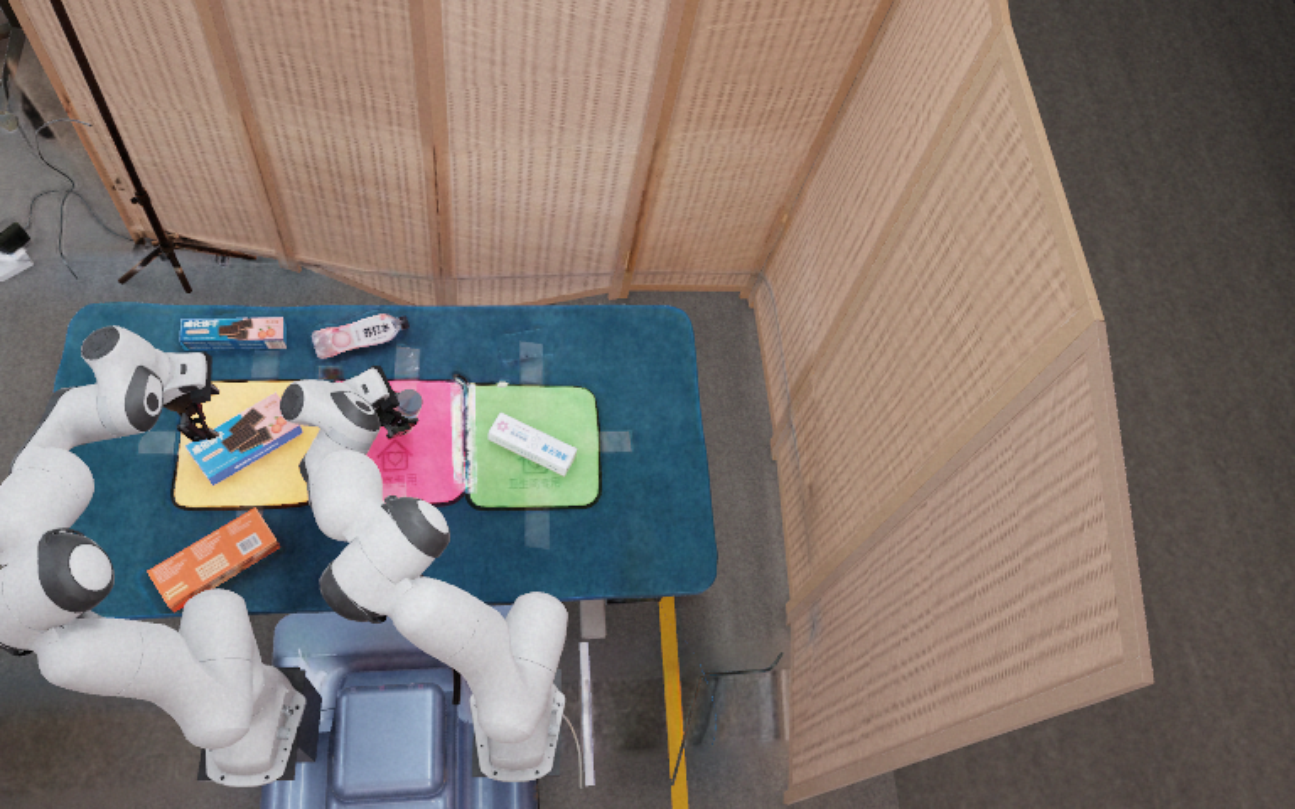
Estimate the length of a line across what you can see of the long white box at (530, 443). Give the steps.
True span ~ 19.5 cm
Opposite edges: (492, 425), (572, 463)
Span in pixels = sqrt((572 - 492)**2 + (463 - 425)**2) = 89 px
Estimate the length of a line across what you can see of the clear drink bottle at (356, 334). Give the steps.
True span ~ 19.5 cm
Opposite edges: (314, 346), (400, 323)
Span in pixels = sqrt((400 - 314)**2 + (346 - 323)**2) = 89 px
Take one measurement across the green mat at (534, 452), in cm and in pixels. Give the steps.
True span ~ 39.8 cm
Opposite edges: (466, 384), (589, 507)
Span in pixels = sqrt((589 - 466)**2 + (507 - 384)**2) = 174 px
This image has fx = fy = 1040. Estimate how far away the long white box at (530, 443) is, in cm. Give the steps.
Distance = focal length * true span / span in pixels = 1040 * 19.5 / 89 = 227.9 cm
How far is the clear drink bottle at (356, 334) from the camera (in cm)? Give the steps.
Distance = focal length * true span / span in pixels = 1040 * 19.5 / 89 = 227.9 cm
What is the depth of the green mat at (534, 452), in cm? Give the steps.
Distance = focal length * true span / span in pixels = 1040 * 39.8 / 174 = 237.9 cm
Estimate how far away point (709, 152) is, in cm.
274.8
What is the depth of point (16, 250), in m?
3.097
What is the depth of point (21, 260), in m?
3.123
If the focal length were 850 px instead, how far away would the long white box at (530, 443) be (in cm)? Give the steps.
Distance = focal length * true span / span in pixels = 850 * 19.5 / 89 = 186.2 cm
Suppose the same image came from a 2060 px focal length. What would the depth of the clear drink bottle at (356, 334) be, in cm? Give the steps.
Distance = focal length * true span / span in pixels = 2060 * 19.5 / 89 = 451.3 cm
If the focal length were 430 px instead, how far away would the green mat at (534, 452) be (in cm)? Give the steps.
Distance = focal length * true span / span in pixels = 430 * 39.8 / 174 = 98.4 cm
